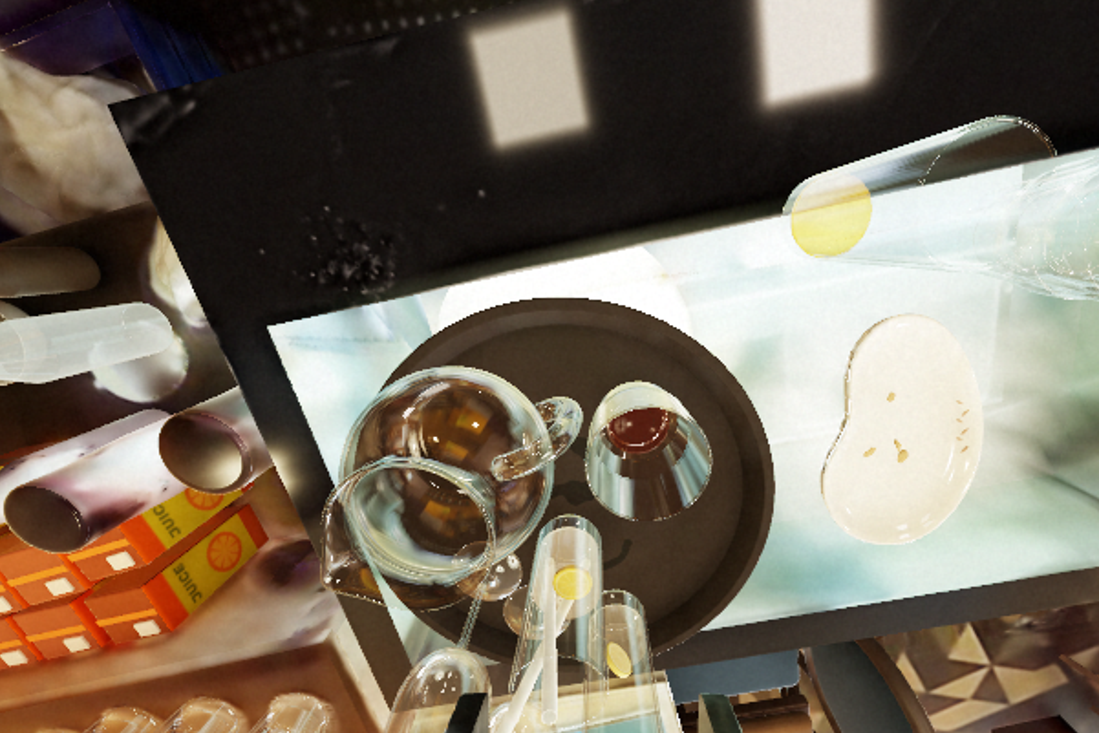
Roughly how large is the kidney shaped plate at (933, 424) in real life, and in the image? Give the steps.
True size ≈ 18.9 cm
Endpoints: (882, 544), (937, 321)
Apparent size = √((937 - 882)² + (544 - 321)²) = 230 px
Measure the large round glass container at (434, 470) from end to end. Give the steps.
True size ≈ 15.3 cm
Endpoints: (406, 610), (482, 371)
Apparent size = √((482 - 406)² + (610 - 371)²) = 251 px
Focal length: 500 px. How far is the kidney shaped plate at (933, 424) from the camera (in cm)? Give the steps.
Distance = focal length · true size / apparent size = 500 · 18.9 / 230 = 41.1 cm
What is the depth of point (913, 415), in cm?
40.5
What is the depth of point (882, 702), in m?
1.07
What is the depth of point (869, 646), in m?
1.08
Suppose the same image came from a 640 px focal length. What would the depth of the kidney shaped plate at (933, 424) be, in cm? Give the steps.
Distance = focal length · true size / apparent size = 640 · 18.9 / 230 = 52.6 cm
